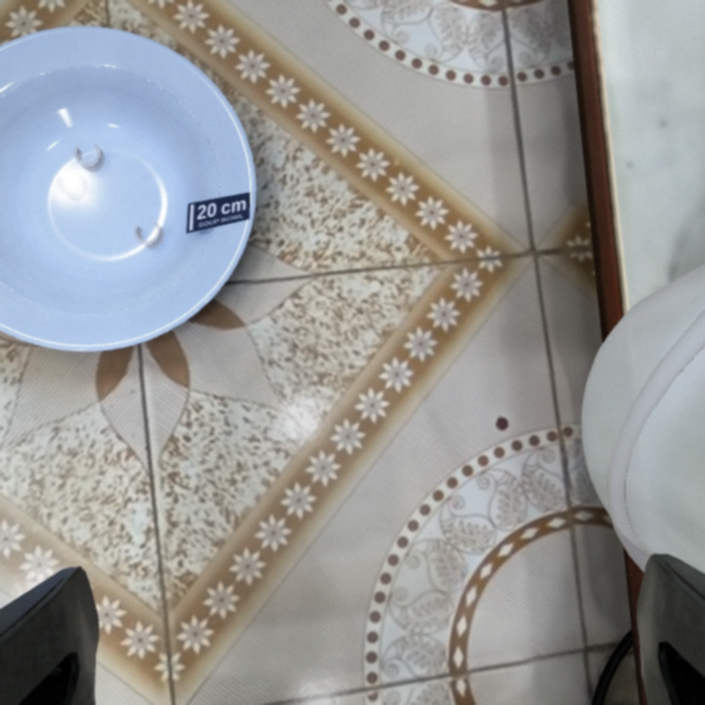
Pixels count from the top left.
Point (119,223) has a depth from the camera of 40.4 centimetres.
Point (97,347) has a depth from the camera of 36.7 centimetres.
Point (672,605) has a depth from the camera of 8.5 centimetres.
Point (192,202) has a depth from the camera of 40.4 centimetres.
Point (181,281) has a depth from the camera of 38.0 centimetres.
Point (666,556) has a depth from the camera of 9.3 centimetres.
